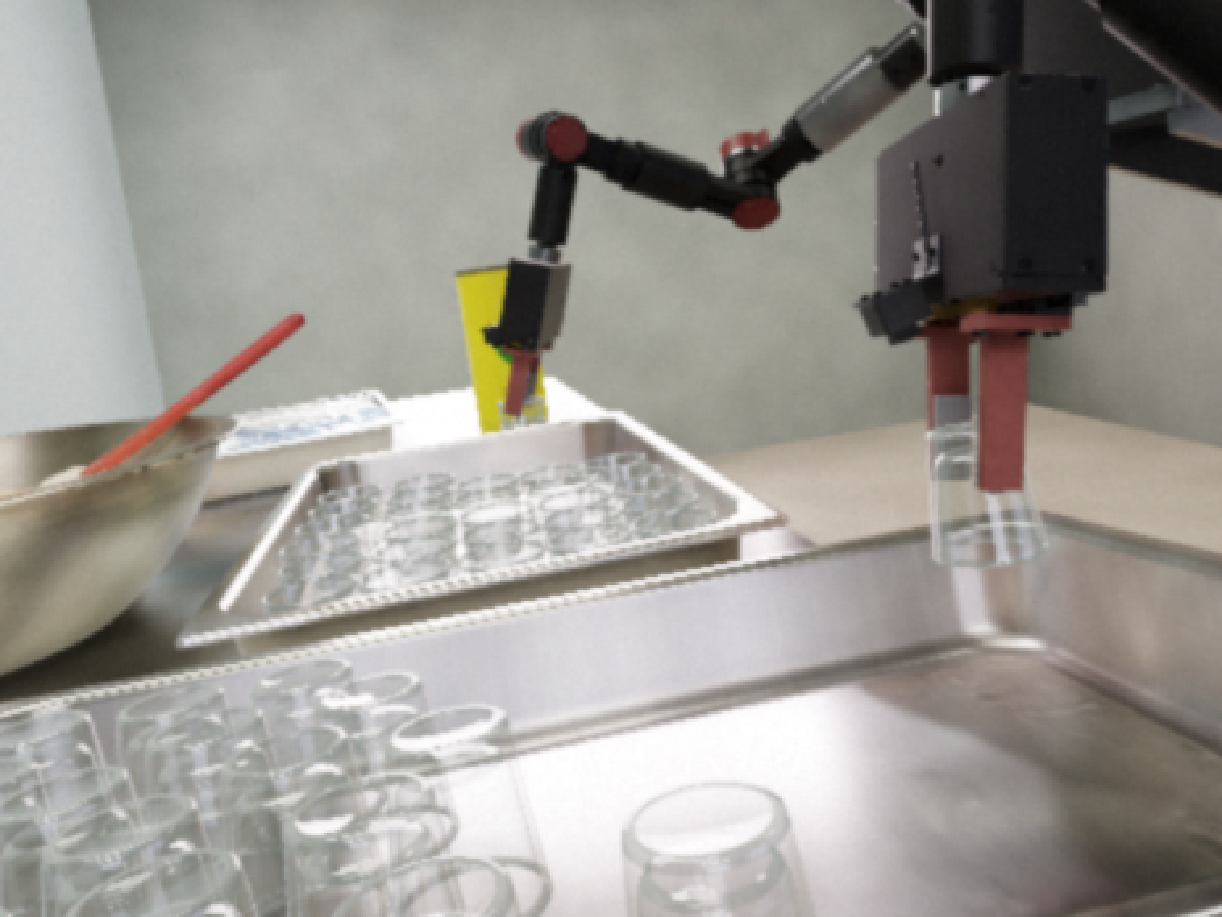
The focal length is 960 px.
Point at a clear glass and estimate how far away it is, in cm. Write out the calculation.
Position in the image: (973, 541)
Edges: (929, 499), (1034, 490)
Size in the image = sqrt((1034 - 929)^2 + (499 - 490)^2) = 105 px
Real size: about 4.6 cm
Depth = focal length * real size / size in the image = 960 * 4.6 / 105 = 42.1 cm
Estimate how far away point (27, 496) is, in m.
0.578
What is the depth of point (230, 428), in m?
0.779
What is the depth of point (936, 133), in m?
0.445
